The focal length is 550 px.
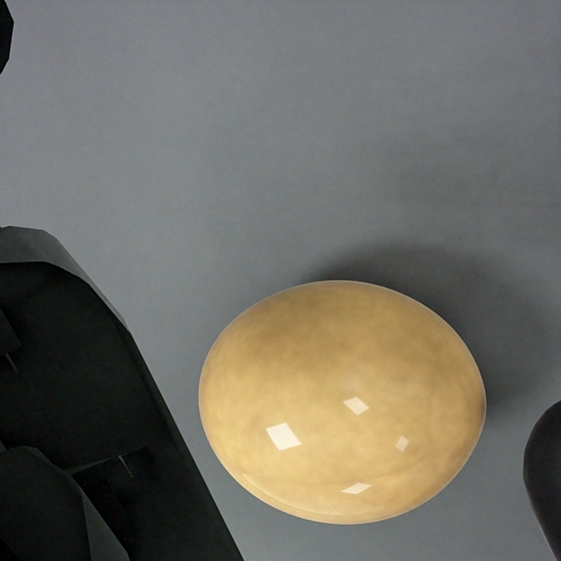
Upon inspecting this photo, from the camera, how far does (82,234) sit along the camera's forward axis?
23.2cm

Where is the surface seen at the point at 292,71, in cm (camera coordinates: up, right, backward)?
(5.7, 0.3, -15.0)

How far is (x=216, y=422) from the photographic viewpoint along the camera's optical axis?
0.471 ft

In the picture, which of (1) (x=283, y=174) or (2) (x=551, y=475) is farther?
(1) (x=283, y=174)

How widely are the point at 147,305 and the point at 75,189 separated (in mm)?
56

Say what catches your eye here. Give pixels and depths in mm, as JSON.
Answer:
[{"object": "lemon", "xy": [334, 435], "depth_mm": 124}]

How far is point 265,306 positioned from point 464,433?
0.194ft

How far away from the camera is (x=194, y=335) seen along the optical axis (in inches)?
9.07

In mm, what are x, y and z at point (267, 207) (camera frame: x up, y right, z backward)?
(23, -4, -178)

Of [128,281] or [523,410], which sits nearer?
[523,410]

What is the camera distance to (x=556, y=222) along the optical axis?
0.137 m

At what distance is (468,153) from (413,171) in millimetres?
15

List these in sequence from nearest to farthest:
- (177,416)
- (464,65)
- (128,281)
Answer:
(464,65), (128,281), (177,416)

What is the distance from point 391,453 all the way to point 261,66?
108 mm

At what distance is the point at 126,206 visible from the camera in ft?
0.690

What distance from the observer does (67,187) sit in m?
0.221

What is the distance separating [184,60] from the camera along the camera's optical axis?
16.5 cm

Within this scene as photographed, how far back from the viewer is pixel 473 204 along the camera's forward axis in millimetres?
145
